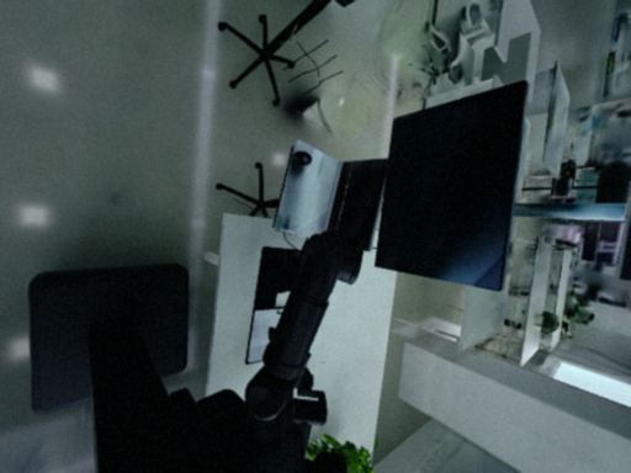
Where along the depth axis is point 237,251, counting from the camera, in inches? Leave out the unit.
41.5
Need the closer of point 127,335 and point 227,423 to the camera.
point 227,423
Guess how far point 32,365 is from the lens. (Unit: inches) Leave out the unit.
42.4
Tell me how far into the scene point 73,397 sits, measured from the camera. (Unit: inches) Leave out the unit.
45.7
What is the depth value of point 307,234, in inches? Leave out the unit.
43.3
